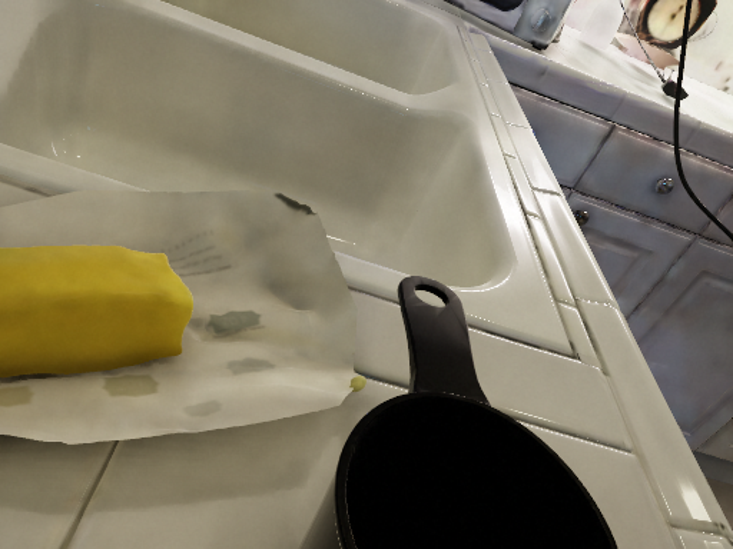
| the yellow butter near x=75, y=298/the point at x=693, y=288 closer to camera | the yellow butter near x=75, y=298 |
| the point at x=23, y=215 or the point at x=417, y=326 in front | the point at x=417, y=326 |
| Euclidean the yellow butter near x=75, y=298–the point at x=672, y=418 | 29 cm |
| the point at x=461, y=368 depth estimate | 18 cm |
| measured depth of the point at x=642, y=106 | 102 cm |
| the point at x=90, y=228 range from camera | 25 cm |
